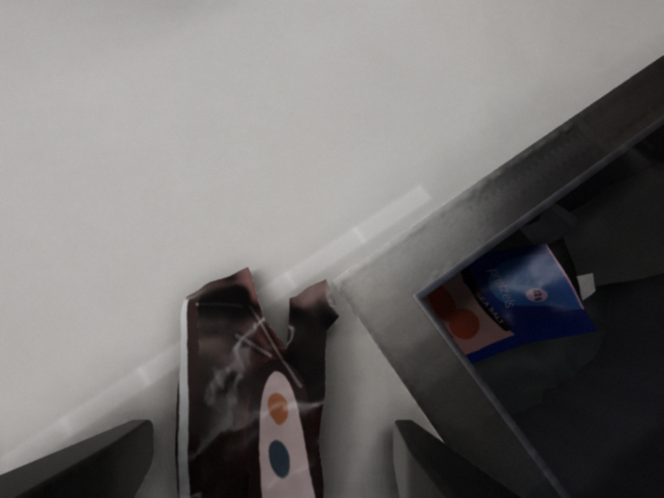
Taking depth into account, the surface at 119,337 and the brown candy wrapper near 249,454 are 5 centimeters apart.
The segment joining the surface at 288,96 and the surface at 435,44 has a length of 5 centimeters.
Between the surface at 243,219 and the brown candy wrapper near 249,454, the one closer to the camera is the brown candy wrapper near 249,454.
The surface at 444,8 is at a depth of 11 centimeters.
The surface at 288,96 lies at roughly 10 centimeters from the camera.
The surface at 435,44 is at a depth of 11 centimeters.
